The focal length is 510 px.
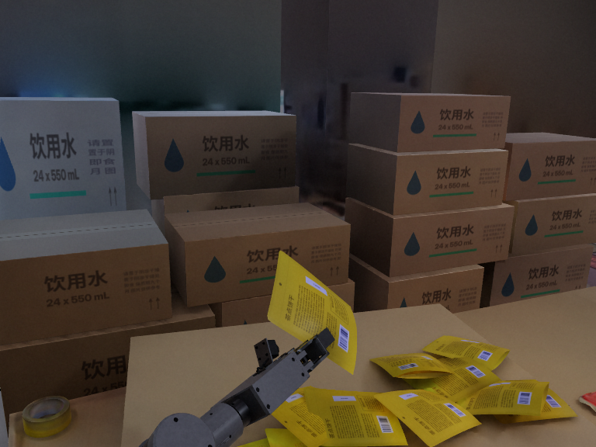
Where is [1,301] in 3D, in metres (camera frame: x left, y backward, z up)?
(0.784, -1.352, -0.206)

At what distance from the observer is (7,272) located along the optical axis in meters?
1.339

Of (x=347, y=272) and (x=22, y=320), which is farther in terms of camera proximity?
(x=347, y=272)

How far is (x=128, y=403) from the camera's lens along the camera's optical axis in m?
1.125

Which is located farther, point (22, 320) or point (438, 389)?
point (22, 320)

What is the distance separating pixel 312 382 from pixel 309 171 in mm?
1631

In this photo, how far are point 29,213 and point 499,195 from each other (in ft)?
5.712

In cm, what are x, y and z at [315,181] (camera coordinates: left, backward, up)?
(-9.1, -264.9, 21.5)

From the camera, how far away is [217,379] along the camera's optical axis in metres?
1.225

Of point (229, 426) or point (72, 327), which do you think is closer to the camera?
point (229, 426)

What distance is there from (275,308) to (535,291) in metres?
1.823

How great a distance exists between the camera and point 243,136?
2.141 metres

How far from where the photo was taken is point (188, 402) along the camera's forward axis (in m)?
1.134

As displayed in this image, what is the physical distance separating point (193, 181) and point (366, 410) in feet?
4.347

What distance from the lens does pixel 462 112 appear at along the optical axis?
1.843 metres

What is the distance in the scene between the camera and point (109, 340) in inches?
58.40

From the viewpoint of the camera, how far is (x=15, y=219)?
1713 mm

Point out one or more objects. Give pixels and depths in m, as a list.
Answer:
- yellow tape roll (58, 408): 1.366 m
- brown carton (478, 122): 1.883 m
